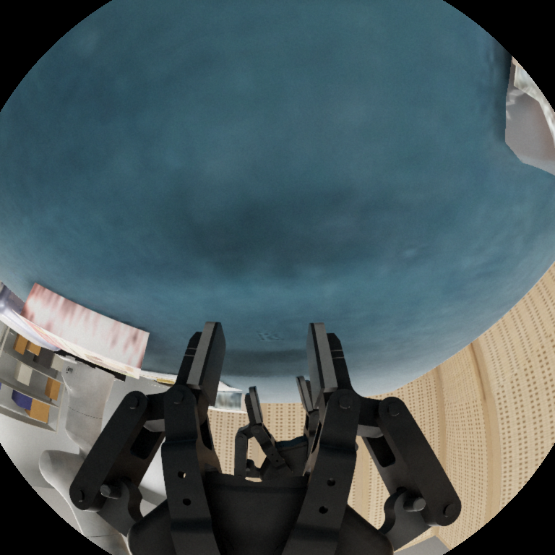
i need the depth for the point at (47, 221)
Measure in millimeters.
approx. 83 mm
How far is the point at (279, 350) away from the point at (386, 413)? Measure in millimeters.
approx. 170 mm
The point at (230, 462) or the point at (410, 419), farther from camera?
the point at (230, 462)
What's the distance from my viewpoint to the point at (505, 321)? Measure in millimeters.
approx. 464 mm
